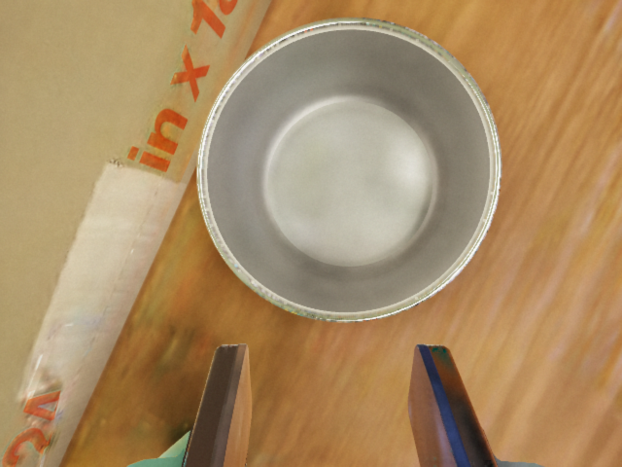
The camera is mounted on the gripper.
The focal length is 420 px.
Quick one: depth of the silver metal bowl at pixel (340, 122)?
roughly 212 millimetres
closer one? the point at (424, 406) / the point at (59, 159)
the point at (424, 406)
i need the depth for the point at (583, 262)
roughly 197 millimetres
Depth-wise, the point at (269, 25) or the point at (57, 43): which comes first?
the point at (57, 43)
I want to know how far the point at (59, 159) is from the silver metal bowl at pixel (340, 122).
roughly 129 millimetres
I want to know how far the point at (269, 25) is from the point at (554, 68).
roughly 142 millimetres
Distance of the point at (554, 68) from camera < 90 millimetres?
nope
